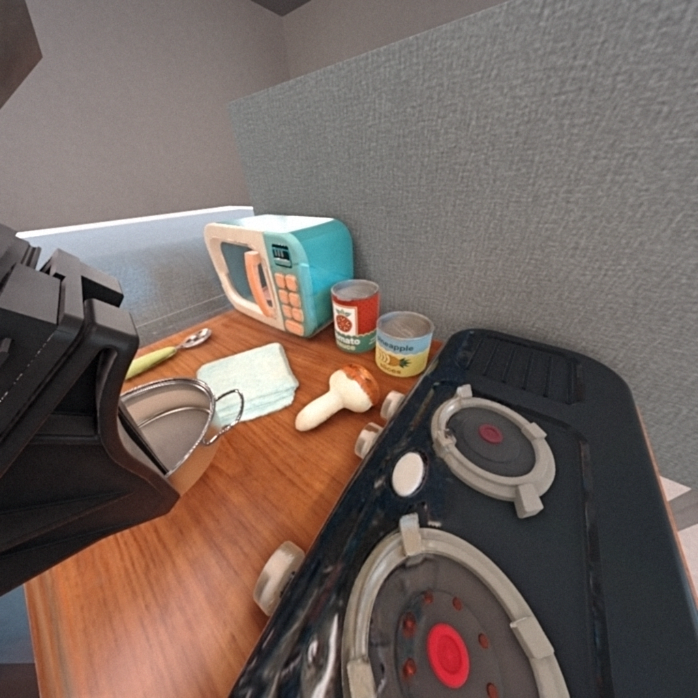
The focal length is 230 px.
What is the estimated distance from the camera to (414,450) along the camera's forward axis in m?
0.165

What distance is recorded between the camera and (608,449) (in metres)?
0.156

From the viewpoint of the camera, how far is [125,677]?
118 mm

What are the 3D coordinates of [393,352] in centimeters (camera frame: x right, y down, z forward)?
(5.1, 0.4, 26.5)

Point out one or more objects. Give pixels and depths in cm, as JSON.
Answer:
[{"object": "green-handled utensil", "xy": [153, 356], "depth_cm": 31.7}, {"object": "mushroom", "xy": [360, 395], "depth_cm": 21.7}, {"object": "tomato sauce can", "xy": [364, 313], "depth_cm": 28.9}]

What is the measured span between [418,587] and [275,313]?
1.096ft

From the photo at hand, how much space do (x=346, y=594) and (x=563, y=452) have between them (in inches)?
6.47

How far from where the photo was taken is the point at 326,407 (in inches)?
8.81

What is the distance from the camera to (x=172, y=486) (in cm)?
11.9

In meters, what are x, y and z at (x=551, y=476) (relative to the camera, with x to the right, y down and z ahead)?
(0.127, 0.079, 0.144)

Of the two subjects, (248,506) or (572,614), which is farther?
(248,506)

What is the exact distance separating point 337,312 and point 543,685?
0.940ft

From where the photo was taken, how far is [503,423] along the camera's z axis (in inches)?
6.88

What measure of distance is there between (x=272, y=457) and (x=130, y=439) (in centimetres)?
13.3

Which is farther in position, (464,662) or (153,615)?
(153,615)

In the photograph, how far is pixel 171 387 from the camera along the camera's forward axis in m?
0.182

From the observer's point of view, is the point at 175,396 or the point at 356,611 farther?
the point at 175,396

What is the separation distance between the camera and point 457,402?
18.8 centimetres
